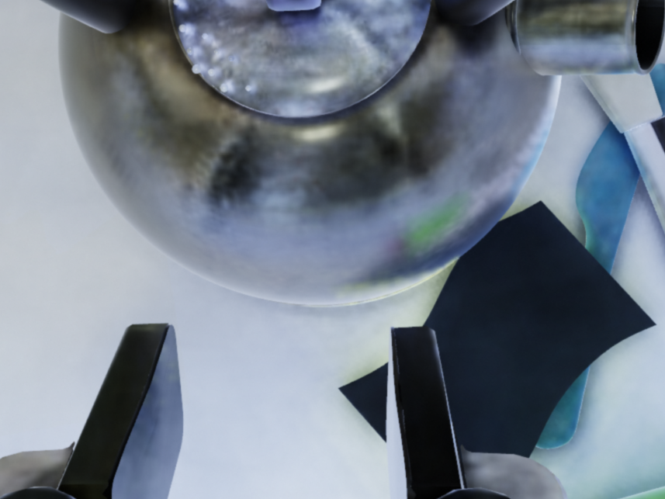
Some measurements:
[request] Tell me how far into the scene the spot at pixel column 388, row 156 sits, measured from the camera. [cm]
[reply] 25.8
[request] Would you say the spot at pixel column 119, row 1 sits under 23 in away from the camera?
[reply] yes
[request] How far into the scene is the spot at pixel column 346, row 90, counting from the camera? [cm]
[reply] 24.2
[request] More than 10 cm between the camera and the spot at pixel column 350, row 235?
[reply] yes
